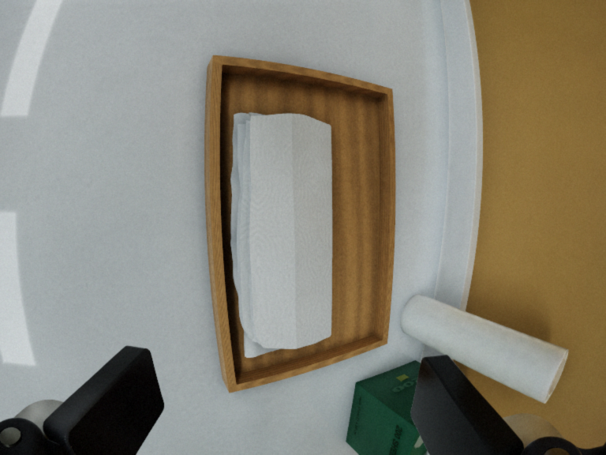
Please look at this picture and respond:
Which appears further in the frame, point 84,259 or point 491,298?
point 491,298

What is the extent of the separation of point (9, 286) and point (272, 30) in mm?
334

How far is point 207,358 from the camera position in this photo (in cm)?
25.2

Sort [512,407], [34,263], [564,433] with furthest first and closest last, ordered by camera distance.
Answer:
[512,407] > [564,433] > [34,263]

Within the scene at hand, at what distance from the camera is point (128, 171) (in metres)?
0.205

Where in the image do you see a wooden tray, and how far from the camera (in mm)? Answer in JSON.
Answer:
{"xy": [214, 82], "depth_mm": 206}

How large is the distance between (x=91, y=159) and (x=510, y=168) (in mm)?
449

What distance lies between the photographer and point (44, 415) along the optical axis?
3.5 cm

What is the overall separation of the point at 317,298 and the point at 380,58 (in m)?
0.282

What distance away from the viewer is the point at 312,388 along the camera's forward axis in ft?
1.029

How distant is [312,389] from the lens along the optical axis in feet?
1.031

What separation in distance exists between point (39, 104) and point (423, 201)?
42.6cm

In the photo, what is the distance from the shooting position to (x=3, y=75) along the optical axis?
0.135m

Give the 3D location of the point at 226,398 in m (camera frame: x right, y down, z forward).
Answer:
(-0.079, 0.175, 0.264)

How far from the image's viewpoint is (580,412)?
0.188 metres

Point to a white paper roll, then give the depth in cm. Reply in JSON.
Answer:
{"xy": [427, 316], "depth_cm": 33.3}

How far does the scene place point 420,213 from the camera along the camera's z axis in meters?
0.364

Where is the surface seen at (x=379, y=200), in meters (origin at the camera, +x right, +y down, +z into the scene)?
(0.083, -0.030, 0.316)

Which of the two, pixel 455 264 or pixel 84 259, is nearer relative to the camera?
pixel 84 259

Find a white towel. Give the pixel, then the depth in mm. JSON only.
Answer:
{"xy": [296, 212], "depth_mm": 248}
